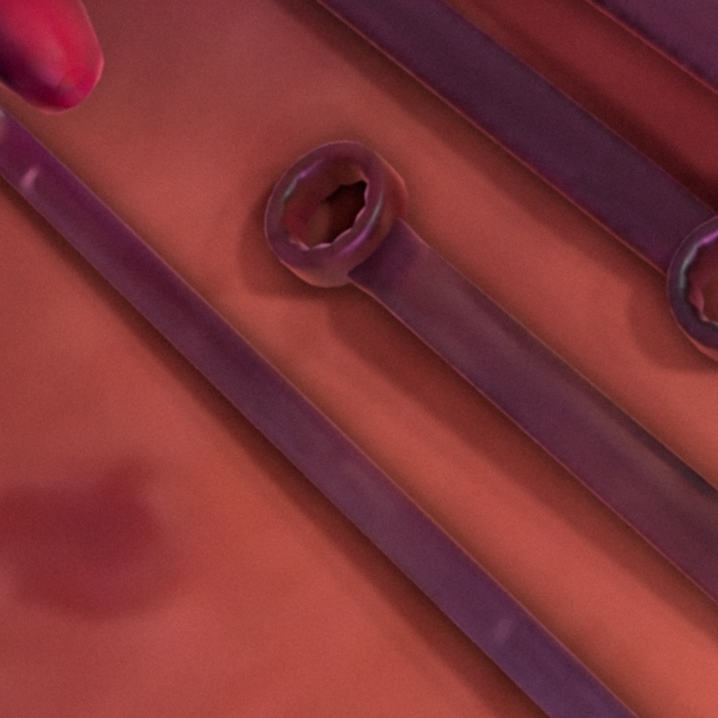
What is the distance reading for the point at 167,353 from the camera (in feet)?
1.131

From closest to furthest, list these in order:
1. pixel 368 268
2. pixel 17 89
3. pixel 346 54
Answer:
pixel 17 89 → pixel 368 268 → pixel 346 54

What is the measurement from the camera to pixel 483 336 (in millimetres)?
314

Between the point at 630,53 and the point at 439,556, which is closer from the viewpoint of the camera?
the point at 439,556

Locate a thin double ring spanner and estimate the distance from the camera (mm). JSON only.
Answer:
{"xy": [109, 237], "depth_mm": 349}

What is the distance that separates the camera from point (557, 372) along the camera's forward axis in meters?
0.310

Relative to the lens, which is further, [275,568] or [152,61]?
[152,61]

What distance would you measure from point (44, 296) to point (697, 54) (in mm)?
106

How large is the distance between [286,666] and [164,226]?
7.0cm

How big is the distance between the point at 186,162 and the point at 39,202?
23mm

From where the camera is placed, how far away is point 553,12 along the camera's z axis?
0.337 metres

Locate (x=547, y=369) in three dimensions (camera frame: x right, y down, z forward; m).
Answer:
(0.025, 0.001, 0.310)

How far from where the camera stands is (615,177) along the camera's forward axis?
1.042 ft

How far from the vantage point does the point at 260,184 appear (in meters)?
0.348

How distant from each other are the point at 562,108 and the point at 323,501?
63 millimetres

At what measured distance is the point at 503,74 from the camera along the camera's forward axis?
0.329m

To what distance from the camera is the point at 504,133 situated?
0.326m

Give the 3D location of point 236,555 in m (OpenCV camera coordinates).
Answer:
(-0.017, 0.027, 0.331)
